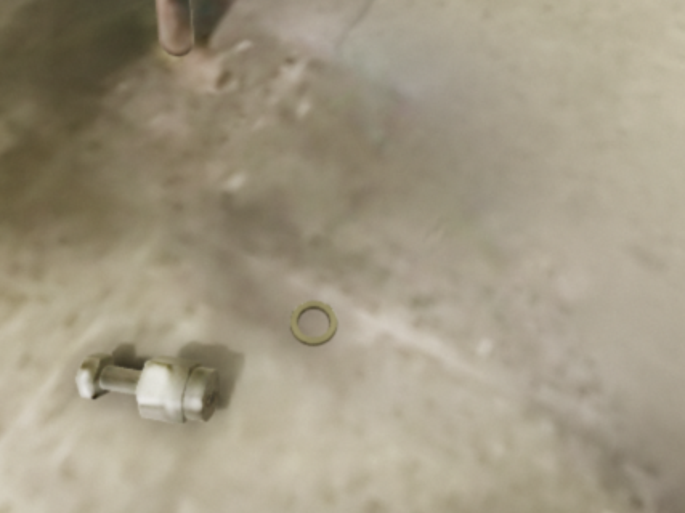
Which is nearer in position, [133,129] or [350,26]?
[133,129]

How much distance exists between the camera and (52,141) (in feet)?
0.81

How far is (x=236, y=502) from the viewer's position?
0.18 meters

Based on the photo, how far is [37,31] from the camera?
0.915 ft

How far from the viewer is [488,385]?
0.20 metres

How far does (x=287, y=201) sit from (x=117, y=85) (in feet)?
0.34

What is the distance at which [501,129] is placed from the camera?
0.26 metres

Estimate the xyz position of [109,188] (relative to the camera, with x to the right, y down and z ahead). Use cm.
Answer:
(-9.8, -2.9, 23.7)

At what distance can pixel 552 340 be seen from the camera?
0.700 feet

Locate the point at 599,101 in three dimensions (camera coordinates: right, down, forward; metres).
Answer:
(0.118, -0.071, 0.270)

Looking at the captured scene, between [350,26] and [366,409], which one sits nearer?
[366,409]

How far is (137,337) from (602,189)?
0.20 meters

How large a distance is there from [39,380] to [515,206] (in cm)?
19.6

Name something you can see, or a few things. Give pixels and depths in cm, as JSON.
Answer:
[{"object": "washer", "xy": [295, 316], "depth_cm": 21.0}, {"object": "small silver bolt", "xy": [162, 393], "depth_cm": 17.7}]

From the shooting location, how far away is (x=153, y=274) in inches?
8.61

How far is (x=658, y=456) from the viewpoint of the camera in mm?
195

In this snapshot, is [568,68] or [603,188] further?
[568,68]

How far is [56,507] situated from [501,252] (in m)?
0.18
